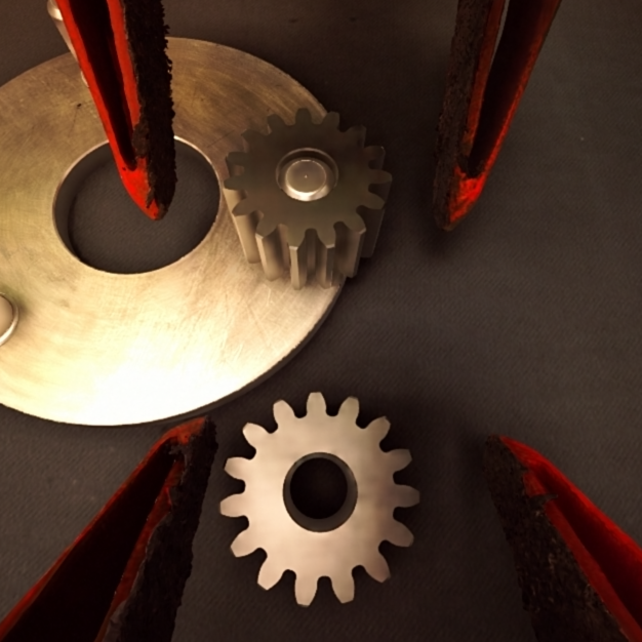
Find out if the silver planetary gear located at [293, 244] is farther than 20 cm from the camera no
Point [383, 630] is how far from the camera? 10.6 cm
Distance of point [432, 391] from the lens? 12.6 cm
